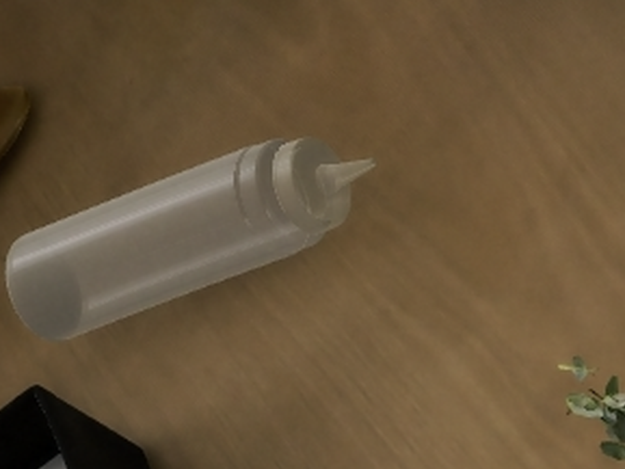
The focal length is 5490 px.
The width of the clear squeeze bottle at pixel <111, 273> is 0.05 m.
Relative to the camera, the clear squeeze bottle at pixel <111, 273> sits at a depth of 2.40 m.
